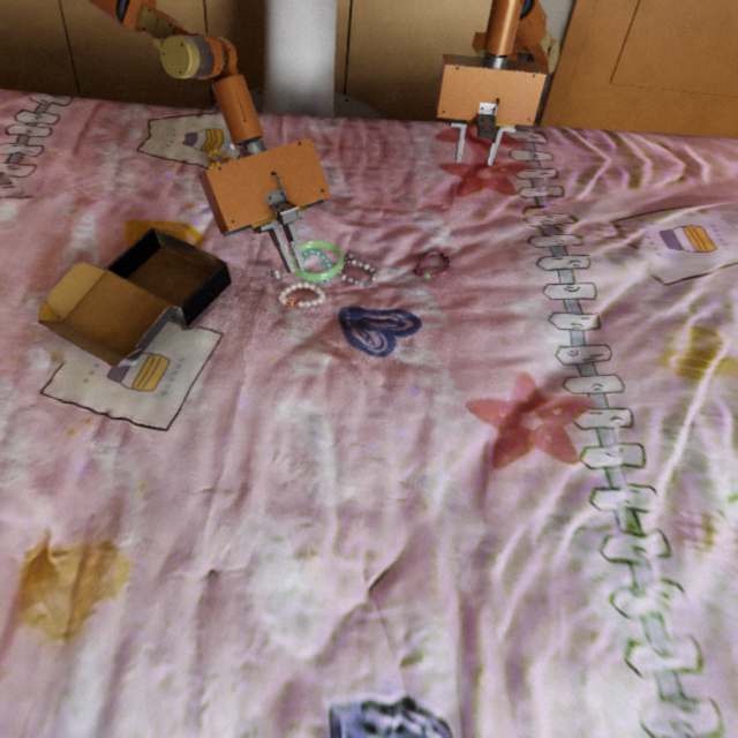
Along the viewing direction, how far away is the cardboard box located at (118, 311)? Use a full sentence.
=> The cardboard box located at (118, 311) sits 1.029 meters from the camera.
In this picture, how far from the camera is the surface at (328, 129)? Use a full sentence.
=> From the viewpoint of this photo, the surface at (328, 129) is 1.430 meters away.
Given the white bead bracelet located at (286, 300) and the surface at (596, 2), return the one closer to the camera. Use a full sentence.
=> Looking at the white bead bracelet located at (286, 300) and the surface at (596, 2), what sits nearer the lens is the white bead bracelet located at (286, 300).
